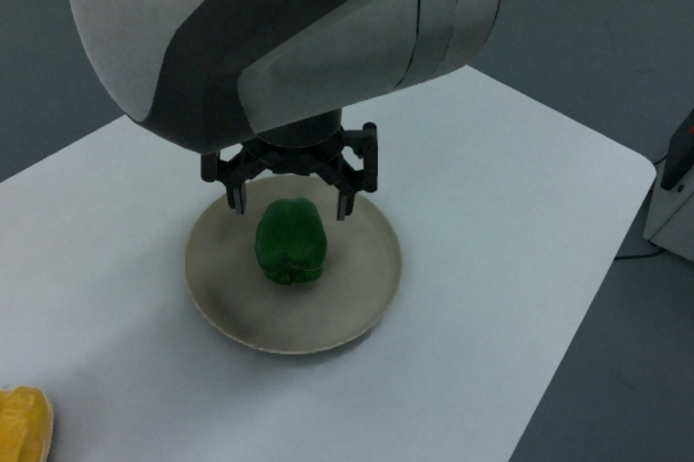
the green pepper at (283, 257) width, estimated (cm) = 7.0
